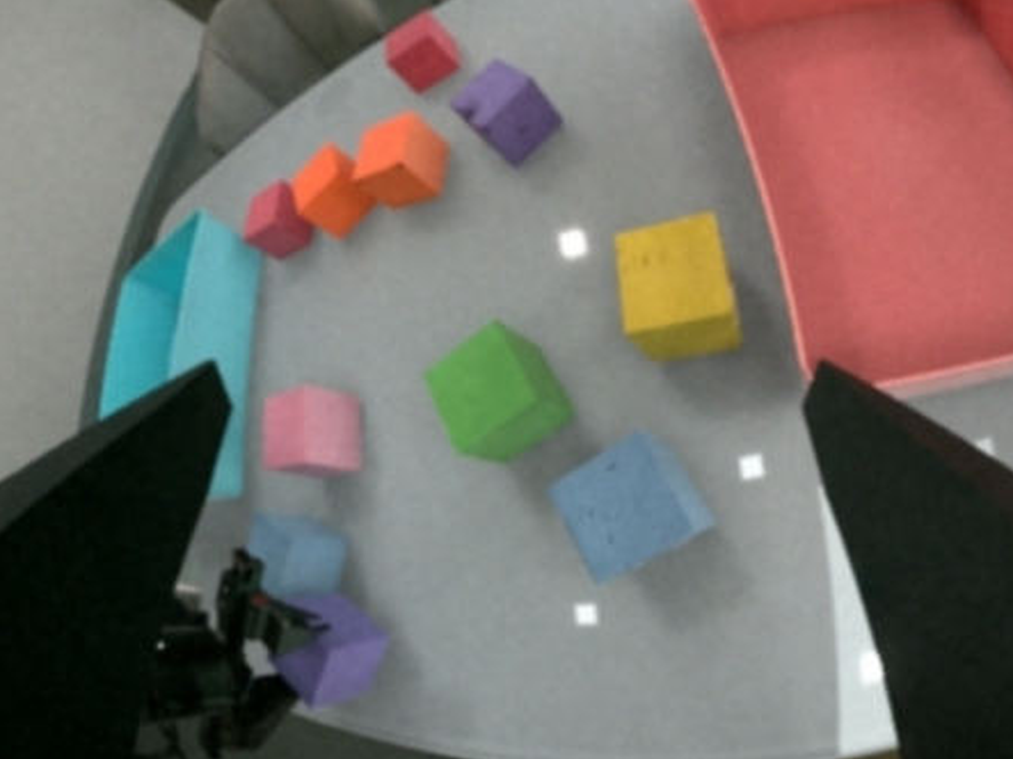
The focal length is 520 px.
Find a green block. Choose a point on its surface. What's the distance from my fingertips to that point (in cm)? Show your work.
Where the fingertips would meet: pixel (514, 398), depth ≈ 7.7 cm
Green block: pixel (513, 394), depth ≈ 28.8 cm
Ahead = object depth − fingertip depth = 28.8 − 7.7 = 21.1 cm
Right of the fingertips ≈ -0.4 cm
Down from the fingertips ≈ 2.0 cm
Total distance = √(ahead² + right² + down²) = √(21.1² + (-0.4)² + 2.0²) = 21.2 cm
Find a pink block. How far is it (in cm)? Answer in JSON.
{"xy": [300, 414], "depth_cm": 36.9}
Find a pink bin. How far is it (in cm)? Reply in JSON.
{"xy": [892, 129], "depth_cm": 27.0}
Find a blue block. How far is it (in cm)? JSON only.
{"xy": [643, 483], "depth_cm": 24.1}
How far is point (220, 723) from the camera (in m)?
0.230
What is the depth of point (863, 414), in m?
0.061
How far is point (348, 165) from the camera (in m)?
0.478
